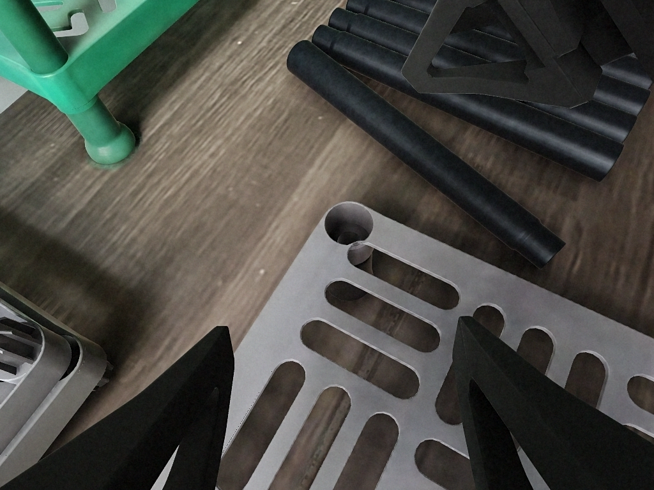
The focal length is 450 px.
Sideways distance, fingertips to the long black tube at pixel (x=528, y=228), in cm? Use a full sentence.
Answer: Laterally, the long black tube at pixel (x=528, y=228) lies away from the gripper tips by 10.0 centimeters to the right.
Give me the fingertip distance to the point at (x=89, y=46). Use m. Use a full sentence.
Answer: Distance from the claw tips to the point at (x=89, y=46) is estimated at 0.229 meters.
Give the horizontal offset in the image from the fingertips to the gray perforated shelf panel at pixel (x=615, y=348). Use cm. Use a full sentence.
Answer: The sideways correction needed to align the end effector with the gray perforated shelf panel at pixel (x=615, y=348) is 10.4 centimeters to the right.
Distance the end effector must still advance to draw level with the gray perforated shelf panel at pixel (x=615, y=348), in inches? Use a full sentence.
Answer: In the pointing direction, the distance still to close between the jaws and the gray perforated shelf panel at pixel (x=615, y=348) is 1.6 inches.
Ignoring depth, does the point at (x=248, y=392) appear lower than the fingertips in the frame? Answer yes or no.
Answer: Yes.
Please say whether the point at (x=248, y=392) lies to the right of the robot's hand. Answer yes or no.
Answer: no
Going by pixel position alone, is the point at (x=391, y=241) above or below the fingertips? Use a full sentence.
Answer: The point at (x=391, y=241) appears above the fingertips in the frame.
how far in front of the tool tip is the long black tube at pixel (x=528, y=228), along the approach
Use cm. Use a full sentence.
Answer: In the pointing direction, the distance still to close between the jaws and the long black tube at pixel (x=528, y=228) is 12.4 centimeters.
